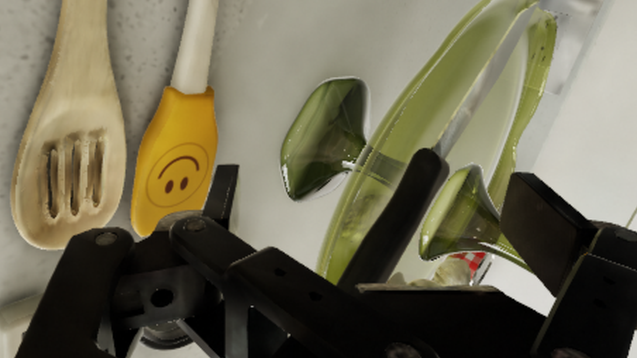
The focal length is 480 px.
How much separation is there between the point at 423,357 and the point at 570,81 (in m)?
0.641

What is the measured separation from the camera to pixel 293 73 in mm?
344

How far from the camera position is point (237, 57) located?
0.960ft

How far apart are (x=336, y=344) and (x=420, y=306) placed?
27 millimetres

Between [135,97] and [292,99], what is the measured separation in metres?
0.134

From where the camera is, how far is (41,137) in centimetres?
20.9

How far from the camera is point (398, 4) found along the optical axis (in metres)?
0.412

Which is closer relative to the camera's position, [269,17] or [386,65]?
[269,17]

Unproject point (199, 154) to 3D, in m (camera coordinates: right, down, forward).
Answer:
(-0.073, -0.015, 0.286)

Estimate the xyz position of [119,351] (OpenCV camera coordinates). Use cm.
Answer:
(-4.4, 3.8, 10.3)

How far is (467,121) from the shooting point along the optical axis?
296mm

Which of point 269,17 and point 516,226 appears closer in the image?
point 516,226

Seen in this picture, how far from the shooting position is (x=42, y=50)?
0.654 ft

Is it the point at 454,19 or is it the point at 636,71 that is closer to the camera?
the point at 454,19

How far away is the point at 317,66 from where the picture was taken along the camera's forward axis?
0.362 m

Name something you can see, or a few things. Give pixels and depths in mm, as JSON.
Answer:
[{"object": "kitchen utensil", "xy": [175, 134], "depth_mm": 263}, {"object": "glass stand", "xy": [461, 203], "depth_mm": 355}, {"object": "wooden slotted spoon", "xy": [85, 81], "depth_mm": 213}, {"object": "black handled knife", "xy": [426, 179], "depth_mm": 270}]

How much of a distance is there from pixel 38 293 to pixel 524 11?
1.078ft

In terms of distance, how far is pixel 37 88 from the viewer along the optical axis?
0.205 m
